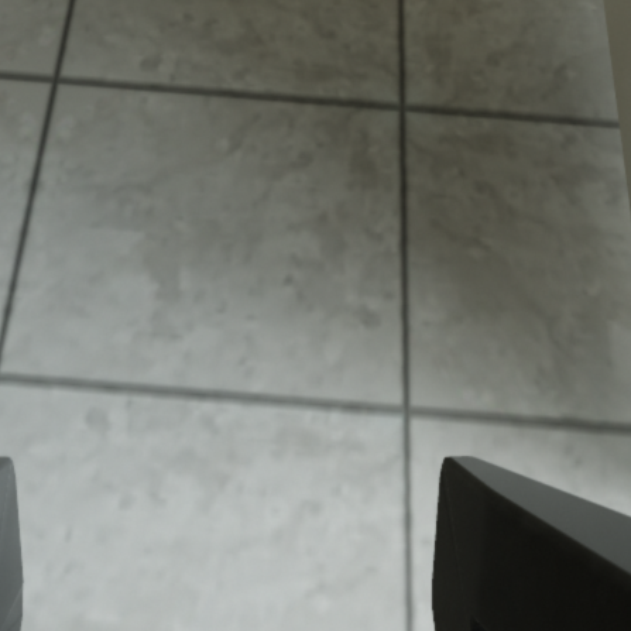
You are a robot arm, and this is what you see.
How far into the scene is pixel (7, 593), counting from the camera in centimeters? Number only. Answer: 9.4
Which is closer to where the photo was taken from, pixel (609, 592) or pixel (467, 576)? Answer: pixel (609, 592)
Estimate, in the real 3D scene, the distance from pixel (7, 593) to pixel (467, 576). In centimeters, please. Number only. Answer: 3.5
